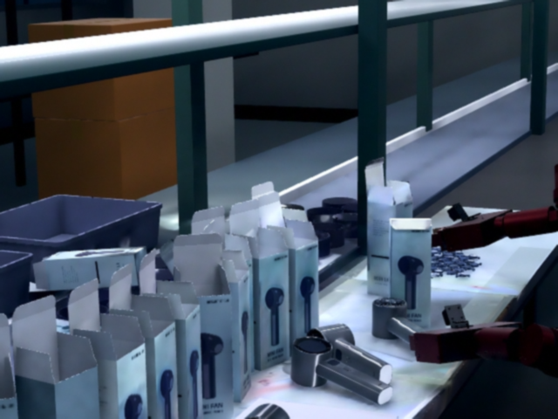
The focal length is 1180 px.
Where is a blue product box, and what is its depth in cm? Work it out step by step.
Location: (410, 231)
Opposite edges: (388, 272), (430, 272)
Span in the image = 430 - 388 = 42 px
True span ≈ 7.1 cm
Depth = focal length × true span / span in the image = 1180 × 7.1 / 42 = 199.5 cm
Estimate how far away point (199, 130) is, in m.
2.624
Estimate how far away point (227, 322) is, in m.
1.604
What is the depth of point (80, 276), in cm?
220.6
